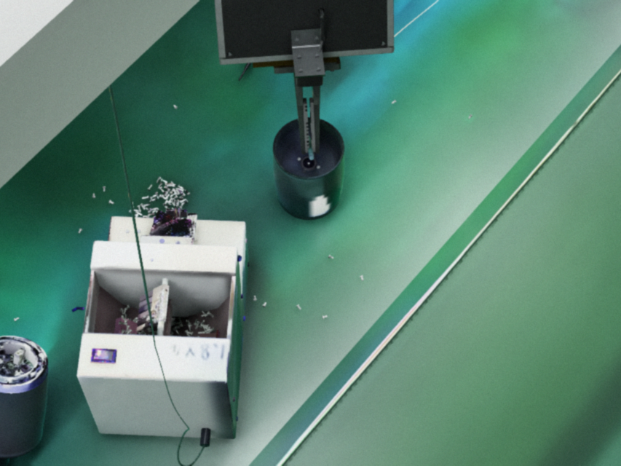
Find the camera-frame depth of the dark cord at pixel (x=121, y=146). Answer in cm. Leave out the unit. 80
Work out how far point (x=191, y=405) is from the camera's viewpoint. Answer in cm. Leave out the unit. 130
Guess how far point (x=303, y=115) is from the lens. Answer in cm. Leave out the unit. 139
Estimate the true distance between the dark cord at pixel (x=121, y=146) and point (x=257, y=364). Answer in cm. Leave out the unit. 64
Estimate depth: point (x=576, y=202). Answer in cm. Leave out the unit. 150
